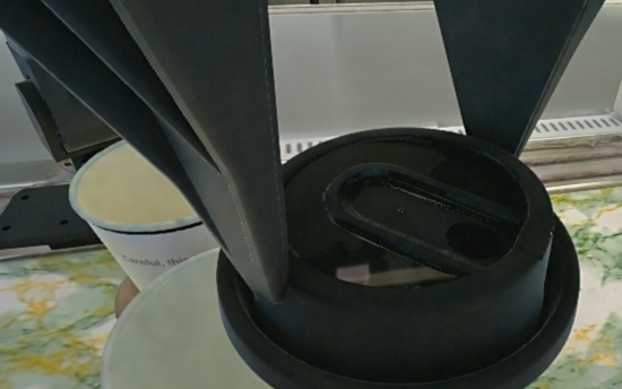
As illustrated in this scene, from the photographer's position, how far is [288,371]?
0.312 ft

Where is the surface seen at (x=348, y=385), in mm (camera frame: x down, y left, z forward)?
(36, -8, 90)

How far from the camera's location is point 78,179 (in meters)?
0.261

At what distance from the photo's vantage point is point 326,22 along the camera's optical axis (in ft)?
2.724

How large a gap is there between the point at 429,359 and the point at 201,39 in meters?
0.070

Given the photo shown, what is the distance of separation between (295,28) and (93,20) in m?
0.770

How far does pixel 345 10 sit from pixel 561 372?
0.761 metres

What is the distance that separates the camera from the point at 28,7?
0.092 metres

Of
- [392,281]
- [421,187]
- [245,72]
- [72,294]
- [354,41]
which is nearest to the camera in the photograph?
[245,72]

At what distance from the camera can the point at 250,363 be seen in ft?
0.342

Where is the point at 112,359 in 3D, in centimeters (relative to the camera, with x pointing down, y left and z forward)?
(5.5, 6.0, 17.4)

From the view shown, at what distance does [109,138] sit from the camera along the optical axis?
0.377m

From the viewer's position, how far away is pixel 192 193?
10.1 centimetres

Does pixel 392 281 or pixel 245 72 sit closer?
pixel 245 72

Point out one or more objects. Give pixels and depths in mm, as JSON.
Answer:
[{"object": "black cup lid", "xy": [381, 273], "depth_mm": 99}]

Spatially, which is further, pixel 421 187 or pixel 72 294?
pixel 72 294

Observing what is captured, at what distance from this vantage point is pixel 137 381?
0.185 meters

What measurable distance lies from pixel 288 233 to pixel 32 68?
27.5cm
